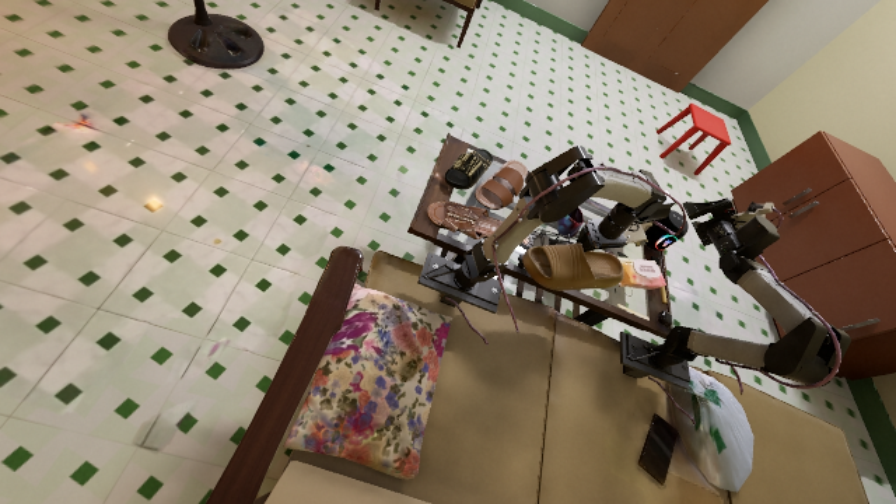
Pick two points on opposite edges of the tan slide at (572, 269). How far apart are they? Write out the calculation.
Actual span ≈ 12.0 cm
Edge pixels: (571, 243), (573, 289)
Span in the image = √((573 − 571)² + (289 − 243)²) = 46 px
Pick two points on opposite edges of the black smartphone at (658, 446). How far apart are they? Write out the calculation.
Actual span ≈ 16.8 cm
Edge pixels: (650, 474), (667, 421)
Span in the image = √((667 − 650)² + (474 − 421)²) = 56 px
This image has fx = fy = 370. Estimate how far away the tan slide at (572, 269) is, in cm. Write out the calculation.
Distance = focal length × actual span ÷ span in the image = 370 × 12.0 ÷ 46 = 96.5 cm
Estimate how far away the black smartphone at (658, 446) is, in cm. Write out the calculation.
Distance = focal length × actual span ÷ span in the image = 370 × 16.8 ÷ 56 = 111.0 cm
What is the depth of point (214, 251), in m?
1.271
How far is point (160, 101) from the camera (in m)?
1.503
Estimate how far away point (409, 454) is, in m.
0.802
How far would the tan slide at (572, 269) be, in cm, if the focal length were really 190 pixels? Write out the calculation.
Distance = focal length × actual span ÷ span in the image = 190 × 12.0 ÷ 46 = 49.6 cm
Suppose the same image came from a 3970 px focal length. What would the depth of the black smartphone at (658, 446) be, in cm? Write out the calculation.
Distance = focal length × actual span ÷ span in the image = 3970 × 16.8 ÷ 56 = 1191.0 cm
